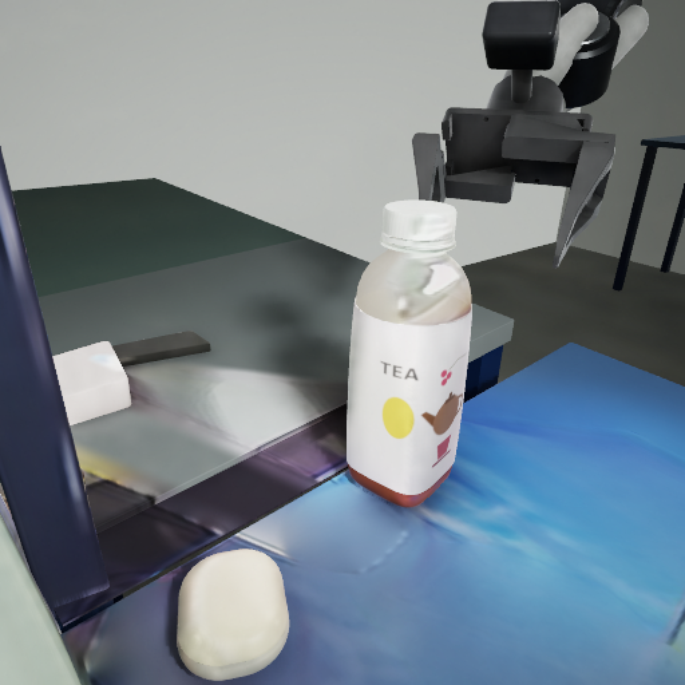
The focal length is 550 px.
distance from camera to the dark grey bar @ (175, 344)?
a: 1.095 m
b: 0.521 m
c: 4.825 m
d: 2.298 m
b: 0.521 m
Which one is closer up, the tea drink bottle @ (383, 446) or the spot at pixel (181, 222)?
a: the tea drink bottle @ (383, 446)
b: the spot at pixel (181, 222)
a: the tea drink bottle @ (383, 446)
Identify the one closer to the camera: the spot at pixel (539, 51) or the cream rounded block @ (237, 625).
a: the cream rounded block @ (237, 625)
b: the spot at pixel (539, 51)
a: the cream rounded block @ (237, 625)
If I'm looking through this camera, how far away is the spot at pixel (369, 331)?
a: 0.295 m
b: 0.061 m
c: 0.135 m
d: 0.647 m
a: 0.295 m
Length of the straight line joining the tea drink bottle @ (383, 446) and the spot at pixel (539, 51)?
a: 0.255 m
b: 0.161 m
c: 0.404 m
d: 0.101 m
a: 0.255 m
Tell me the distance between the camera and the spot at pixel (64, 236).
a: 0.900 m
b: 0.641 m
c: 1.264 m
a: 0.900 m
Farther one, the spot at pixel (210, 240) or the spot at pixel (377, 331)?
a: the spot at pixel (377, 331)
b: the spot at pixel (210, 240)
b: the spot at pixel (210, 240)
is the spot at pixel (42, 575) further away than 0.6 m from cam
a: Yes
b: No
b: No
